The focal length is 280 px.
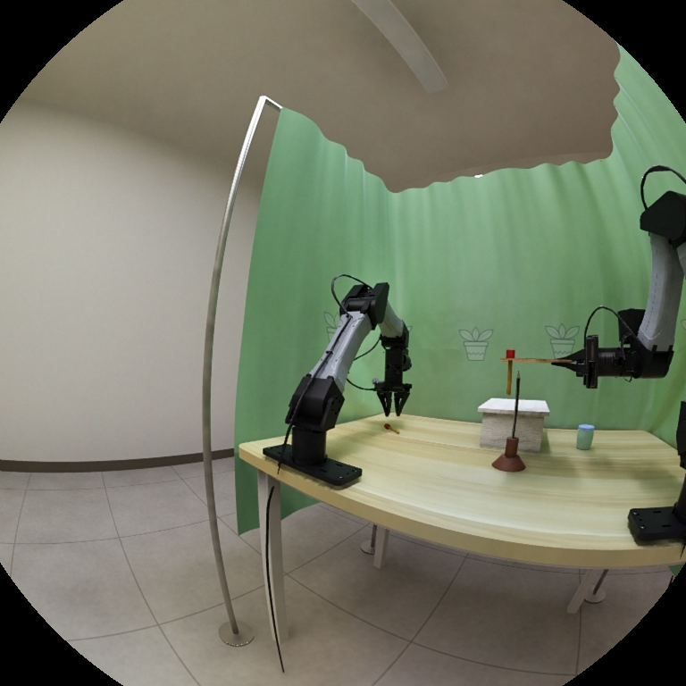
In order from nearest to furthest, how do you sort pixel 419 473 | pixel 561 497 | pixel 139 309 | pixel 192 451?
pixel 561 497 → pixel 419 473 → pixel 139 309 → pixel 192 451

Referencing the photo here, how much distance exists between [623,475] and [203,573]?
1.413 metres

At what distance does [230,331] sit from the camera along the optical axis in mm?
2362

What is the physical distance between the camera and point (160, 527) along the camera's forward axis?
40.30 inches

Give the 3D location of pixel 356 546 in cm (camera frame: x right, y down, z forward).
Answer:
(7.0, 102.8, 116.1)

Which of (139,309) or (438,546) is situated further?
(139,309)

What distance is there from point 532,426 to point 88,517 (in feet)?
6.473

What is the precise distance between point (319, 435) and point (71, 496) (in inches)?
72.23

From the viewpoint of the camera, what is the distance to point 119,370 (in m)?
1.579

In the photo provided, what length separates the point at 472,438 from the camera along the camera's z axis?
0.702m

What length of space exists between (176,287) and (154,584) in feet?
6.597

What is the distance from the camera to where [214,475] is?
6.037 feet

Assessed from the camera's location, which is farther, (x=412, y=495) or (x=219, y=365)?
(x=219, y=365)

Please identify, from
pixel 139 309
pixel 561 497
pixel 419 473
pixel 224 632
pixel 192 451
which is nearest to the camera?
pixel 561 497

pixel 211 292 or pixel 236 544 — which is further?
pixel 236 544

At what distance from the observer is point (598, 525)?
19.1 cm

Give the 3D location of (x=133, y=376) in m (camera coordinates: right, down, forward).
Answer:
(-1.552, 0.248, 1.668)

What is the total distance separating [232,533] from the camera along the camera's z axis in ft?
3.769

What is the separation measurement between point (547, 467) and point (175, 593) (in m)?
1.277

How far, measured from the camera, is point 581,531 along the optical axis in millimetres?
195

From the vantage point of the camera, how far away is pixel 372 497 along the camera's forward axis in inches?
14.47

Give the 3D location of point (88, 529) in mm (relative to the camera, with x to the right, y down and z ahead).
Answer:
(-1269, 930, 757)

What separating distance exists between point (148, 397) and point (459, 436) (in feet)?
6.862
